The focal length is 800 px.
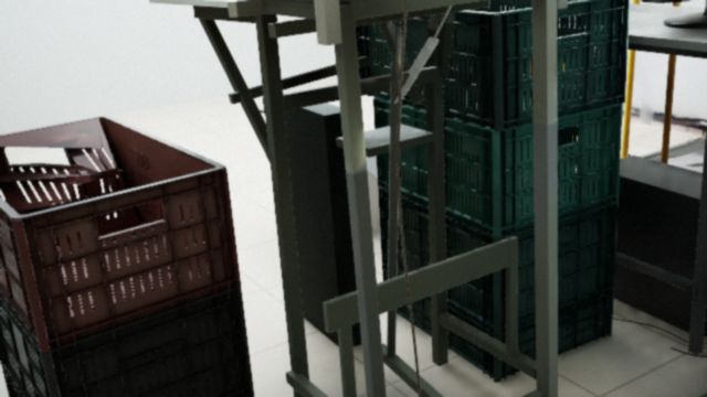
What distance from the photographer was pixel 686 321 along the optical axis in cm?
208.0

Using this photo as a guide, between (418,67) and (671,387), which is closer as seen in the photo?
(418,67)

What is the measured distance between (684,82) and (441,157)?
2458mm

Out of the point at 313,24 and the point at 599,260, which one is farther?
the point at 599,260

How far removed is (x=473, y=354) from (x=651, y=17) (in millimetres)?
1026

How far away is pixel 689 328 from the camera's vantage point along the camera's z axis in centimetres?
207.5

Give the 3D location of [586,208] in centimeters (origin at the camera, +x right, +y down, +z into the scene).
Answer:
(56.3, 2.5, 194.4)

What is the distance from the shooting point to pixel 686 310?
2.072 metres

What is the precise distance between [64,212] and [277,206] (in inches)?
16.66

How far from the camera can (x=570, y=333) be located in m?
2.028

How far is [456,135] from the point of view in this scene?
1869 mm

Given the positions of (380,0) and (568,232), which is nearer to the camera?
(380,0)

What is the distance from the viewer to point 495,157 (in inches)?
68.79

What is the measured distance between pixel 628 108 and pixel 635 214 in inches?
52.59

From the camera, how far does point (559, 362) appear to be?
6.538ft

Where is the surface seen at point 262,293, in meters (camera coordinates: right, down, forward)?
(-0.281, 0.294, 2.475)

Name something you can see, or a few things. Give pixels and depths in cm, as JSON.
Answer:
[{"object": "yellow metal railing", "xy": [671, 93], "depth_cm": 247.1}, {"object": "red plastic crate", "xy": [95, 278], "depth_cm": 142.8}, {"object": "metal-framed workstand", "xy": [363, 301], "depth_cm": 136.9}]

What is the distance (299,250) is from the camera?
2.217 meters
